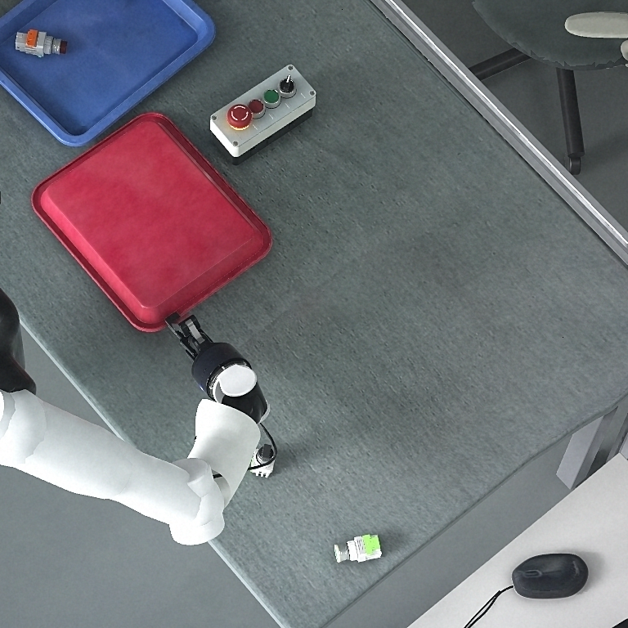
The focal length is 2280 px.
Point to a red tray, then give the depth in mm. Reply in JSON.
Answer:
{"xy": [158, 199], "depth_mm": 3452}

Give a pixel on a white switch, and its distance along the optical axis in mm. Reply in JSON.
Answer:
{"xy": [370, 545], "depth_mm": 3264}

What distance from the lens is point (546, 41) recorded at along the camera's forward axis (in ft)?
13.105

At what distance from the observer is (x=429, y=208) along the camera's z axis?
351.8cm

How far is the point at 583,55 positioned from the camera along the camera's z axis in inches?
156.95

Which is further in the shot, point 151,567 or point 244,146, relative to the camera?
point 151,567

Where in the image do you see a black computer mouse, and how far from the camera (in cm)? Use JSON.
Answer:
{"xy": [547, 583], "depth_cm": 338.5}

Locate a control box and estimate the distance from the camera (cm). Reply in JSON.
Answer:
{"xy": [240, 116], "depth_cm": 346.3}

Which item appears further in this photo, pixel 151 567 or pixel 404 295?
pixel 151 567

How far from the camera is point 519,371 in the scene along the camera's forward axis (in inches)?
134.51

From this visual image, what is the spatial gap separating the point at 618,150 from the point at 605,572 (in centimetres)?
121.6

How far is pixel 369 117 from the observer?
140.85 inches

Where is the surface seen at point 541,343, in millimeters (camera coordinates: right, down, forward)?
(343, 44, 3437)

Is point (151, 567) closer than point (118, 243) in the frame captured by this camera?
No

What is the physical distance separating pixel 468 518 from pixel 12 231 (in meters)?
1.083

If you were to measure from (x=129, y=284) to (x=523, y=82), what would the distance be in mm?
1334

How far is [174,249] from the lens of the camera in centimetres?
341.1

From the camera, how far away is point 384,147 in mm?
3557

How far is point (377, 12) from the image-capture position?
3.654 m

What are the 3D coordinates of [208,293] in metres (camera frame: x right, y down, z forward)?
(-0.158, -0.031, 3.398)

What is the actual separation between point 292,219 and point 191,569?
2.695 ft
